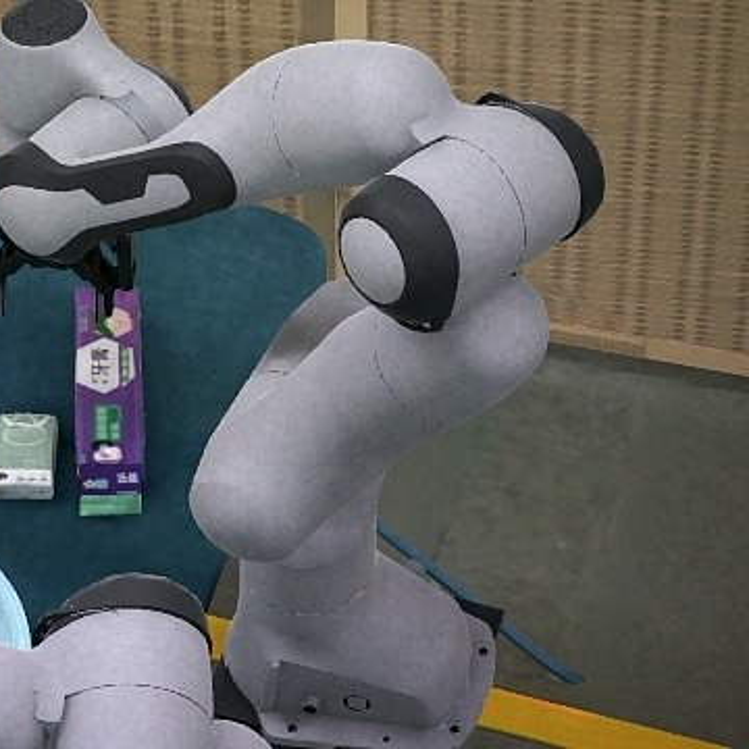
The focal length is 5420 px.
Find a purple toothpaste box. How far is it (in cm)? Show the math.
Location: (109, 404)
Opposite edges: (74, 401), (143, 401)
Apparent size = 143 - 74 = 69 px
Physical size ≈ 5.8 cm
Depth = focal length * physical size / apparent size = 5420 * 5.8 / 69 = 455.6 cm
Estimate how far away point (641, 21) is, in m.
5.100
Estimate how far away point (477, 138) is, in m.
3.943
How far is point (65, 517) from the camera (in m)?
4.594
